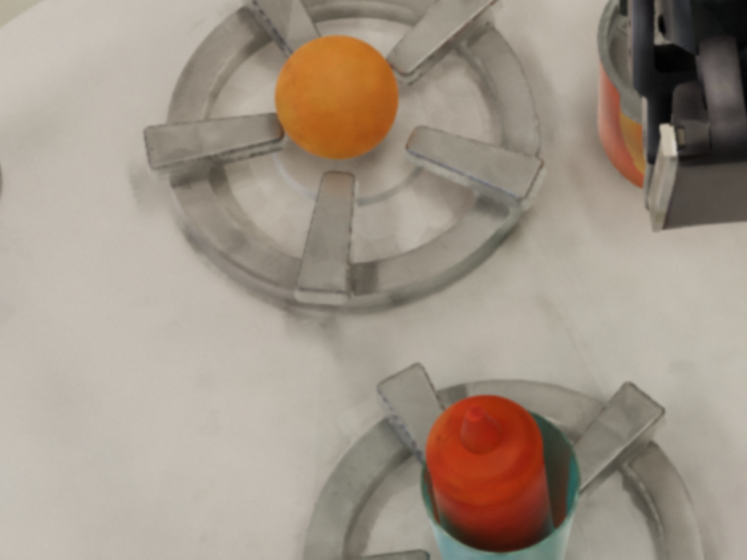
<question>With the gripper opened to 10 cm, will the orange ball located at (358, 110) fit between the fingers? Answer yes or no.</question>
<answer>yes</answer>
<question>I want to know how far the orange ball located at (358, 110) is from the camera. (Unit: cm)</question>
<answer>around 100.9 cm</answer>
